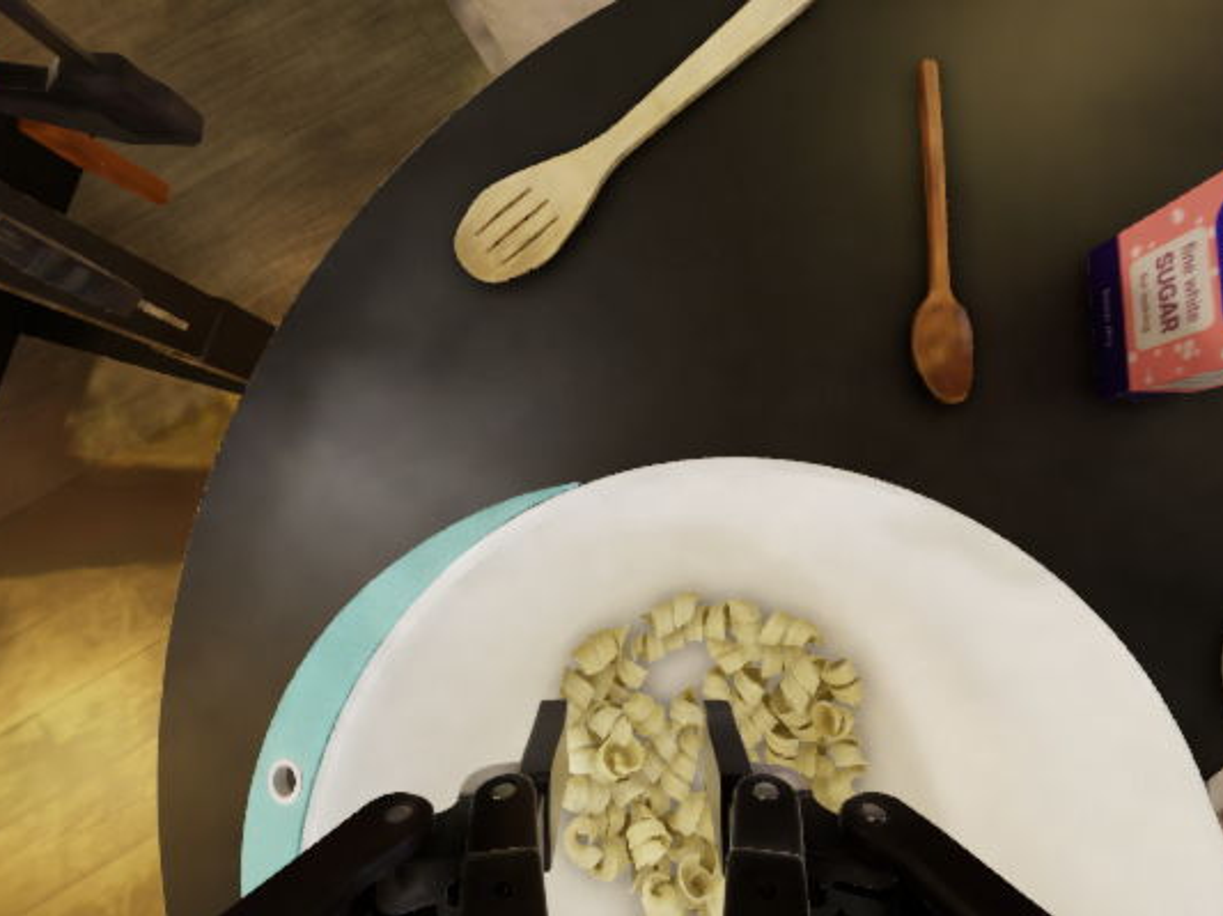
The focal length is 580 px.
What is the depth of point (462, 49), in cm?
121.9
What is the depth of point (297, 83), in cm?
121.4
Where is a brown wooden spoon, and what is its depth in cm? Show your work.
Position in the image: (944, 327)
Edges: (941, 128), (941, 401)
Apparent size = 401 - 128 = 273 px
Actual size: about 17.6 cm
Depth = focal length * actual size / apparent size = 580 * 17.6 / 273 = 37.4 cm
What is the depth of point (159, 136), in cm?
34.5
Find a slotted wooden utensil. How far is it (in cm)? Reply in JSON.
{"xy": [567, 196], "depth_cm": 36.8}
